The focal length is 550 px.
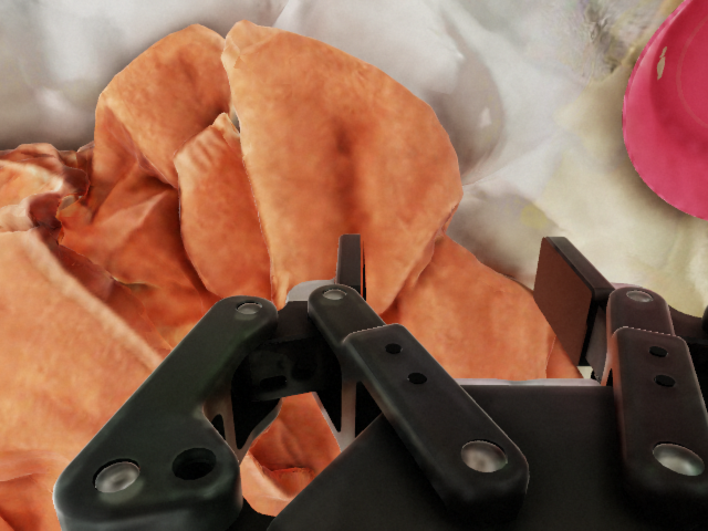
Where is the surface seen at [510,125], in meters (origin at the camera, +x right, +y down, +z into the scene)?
(0.076, -0.068, 0.264)

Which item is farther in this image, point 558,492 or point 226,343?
point 226,343

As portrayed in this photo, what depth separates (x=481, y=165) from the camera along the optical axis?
28.0 centimetres

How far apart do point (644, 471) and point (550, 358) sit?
0.24m

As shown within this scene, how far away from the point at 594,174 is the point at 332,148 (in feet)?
0.45

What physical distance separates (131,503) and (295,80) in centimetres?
17.1

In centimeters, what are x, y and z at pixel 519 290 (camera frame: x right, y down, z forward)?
(8.2, 1.2, 27.1)

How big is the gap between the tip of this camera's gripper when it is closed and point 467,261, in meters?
0.10

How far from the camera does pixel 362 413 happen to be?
101mm

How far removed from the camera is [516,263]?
28.2 cm

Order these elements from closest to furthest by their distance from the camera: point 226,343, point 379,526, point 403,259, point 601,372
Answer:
1. point 379,526
2. point 226,343
3. point 601,372
4. point 403,259

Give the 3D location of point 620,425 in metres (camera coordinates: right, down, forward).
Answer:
(0.040, 0.024, 0.081)

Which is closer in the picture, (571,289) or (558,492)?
(558,492)

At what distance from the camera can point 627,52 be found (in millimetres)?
264

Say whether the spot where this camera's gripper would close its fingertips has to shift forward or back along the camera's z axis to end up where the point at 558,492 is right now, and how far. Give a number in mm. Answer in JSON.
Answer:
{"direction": "back", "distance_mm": 96}

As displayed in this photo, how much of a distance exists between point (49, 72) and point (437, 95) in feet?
0.65

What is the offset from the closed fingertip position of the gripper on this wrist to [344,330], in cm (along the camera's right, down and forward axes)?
(-3.1, 1.4, -6.4)

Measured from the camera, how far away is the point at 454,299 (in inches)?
10.09

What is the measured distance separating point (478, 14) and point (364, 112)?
0.280 feet

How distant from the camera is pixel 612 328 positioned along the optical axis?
0.11m

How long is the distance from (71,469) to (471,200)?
0.25 meters

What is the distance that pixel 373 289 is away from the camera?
0.826 feet

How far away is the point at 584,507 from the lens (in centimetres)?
7.2

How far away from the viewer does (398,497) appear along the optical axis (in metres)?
0.07

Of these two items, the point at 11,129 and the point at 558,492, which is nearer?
the point at 558,492

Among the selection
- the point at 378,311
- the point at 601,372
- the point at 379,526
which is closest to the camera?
the point at 379,526

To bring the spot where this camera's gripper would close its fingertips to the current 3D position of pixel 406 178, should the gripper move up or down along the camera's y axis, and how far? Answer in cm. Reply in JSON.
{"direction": "up", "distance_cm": 3.5}
